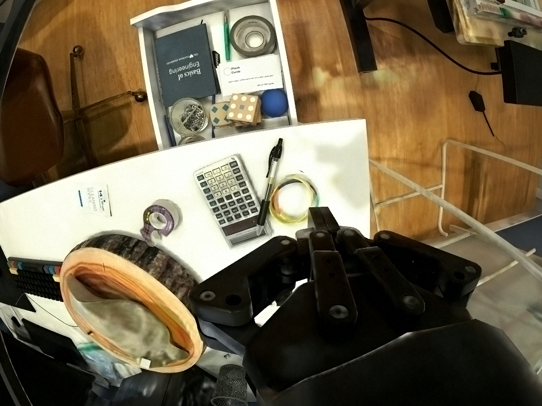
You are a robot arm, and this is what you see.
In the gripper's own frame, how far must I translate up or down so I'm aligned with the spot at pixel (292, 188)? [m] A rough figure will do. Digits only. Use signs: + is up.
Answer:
-0.04
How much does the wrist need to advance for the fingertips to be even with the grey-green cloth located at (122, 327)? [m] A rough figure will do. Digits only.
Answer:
0.09
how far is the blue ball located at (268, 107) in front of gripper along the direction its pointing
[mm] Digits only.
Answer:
382
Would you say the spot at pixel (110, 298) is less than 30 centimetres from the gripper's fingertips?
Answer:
nope
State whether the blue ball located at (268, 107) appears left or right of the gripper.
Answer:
left
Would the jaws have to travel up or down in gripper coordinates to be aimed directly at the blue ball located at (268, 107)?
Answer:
up
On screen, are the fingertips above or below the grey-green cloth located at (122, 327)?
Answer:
above
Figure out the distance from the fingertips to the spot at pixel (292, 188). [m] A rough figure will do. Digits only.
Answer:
0.20
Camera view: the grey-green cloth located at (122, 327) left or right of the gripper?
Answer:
left
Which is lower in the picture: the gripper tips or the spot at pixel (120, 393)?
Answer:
the spot at pixel (120, 393)
